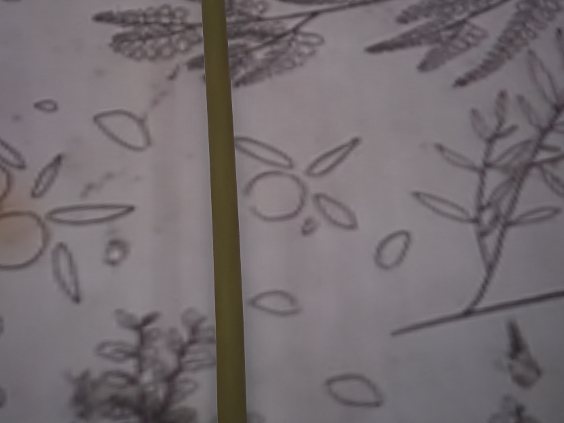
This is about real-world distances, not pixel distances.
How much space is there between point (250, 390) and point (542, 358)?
0.04 metres

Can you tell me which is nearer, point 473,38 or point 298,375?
point 298,375

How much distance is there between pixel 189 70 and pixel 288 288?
0.123 ft

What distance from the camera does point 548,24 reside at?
150 millimetres

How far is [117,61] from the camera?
142 mm

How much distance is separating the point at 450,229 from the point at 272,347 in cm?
3.0

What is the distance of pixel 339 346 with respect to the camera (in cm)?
12.5

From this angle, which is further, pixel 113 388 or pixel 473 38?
pixel 473 38

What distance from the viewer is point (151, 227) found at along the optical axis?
0.429ft

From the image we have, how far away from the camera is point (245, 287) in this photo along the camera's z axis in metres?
0.13

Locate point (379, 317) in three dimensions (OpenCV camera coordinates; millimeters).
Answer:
(13, 14, 127)

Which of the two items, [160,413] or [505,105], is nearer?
[160,413]

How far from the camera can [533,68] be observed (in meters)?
0.15

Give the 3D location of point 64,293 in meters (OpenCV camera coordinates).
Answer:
(-0.029, 0.011, 0.126)

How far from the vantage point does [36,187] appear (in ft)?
0.43

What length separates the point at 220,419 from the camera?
0.316 feet

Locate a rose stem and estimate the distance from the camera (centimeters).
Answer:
(220,125), 11.0 centimeters

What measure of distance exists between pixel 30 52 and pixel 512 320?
8.0 cm
